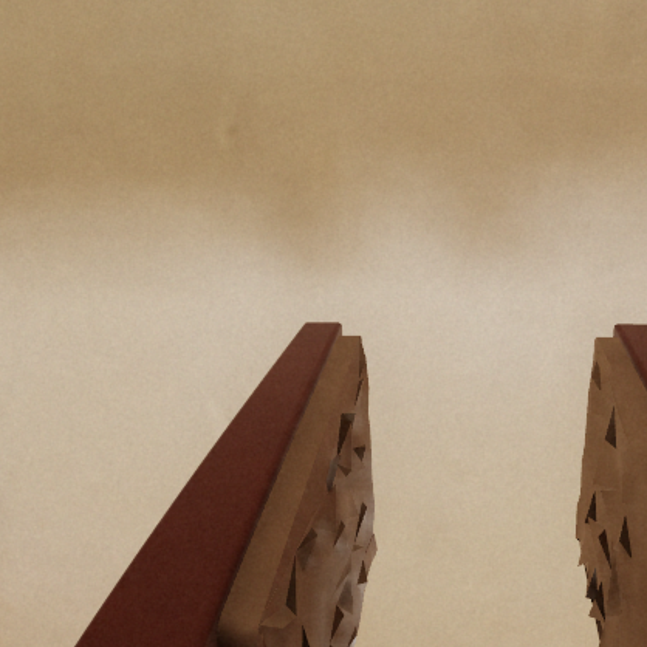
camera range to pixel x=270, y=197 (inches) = 4.5
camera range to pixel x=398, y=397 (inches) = 5.3
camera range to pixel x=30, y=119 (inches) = 4.4
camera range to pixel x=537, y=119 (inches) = 4.1
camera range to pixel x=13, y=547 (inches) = 6.5
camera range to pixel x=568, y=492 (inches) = 5.7
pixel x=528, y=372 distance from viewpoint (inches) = 5.1
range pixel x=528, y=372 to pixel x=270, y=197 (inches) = 2.2
